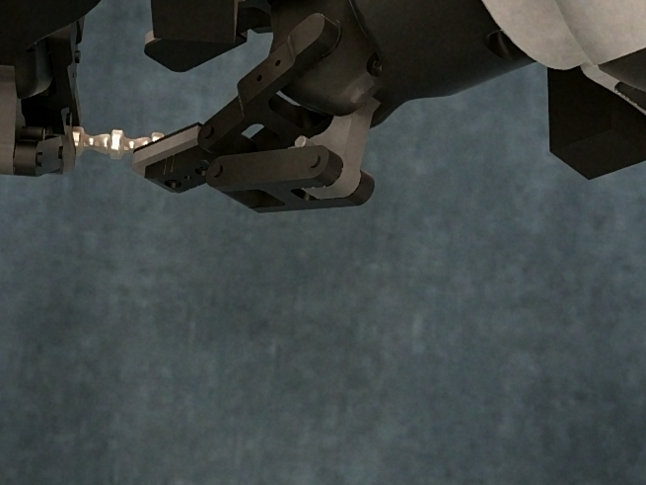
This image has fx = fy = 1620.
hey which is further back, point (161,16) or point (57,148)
Ranking point (161,16) and point (57,148) by depth, the farther comes out as point (57,148).
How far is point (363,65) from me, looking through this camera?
The depth of point (363,65) is 54cm.
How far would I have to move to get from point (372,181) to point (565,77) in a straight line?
Point (565,77) lies at a distance from point (372,181) of about 8cm.
